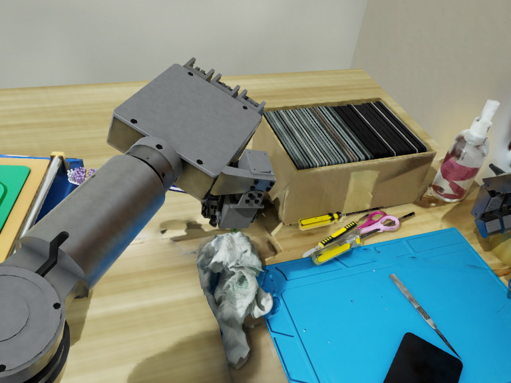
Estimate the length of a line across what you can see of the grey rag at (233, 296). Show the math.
Real span ≈ 6.6 cm
Endpoints: (209, 305), (260, 287)
Span in the image = √((260 - 209)² + (305 - 287)²) = 54 px
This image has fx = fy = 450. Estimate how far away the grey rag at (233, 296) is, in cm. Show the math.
Distance from the camera = focal length · real span / span in the image = 450 · 6.6 / 54 = 55.0 cm
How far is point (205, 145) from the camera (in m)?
0.36
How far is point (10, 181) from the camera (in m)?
0.53
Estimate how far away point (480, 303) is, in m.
0.61
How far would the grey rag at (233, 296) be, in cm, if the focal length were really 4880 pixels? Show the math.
Distance from the camera = focal length · real span / span in the image = 4880 · 6.6 / 54 = 596.4 cm
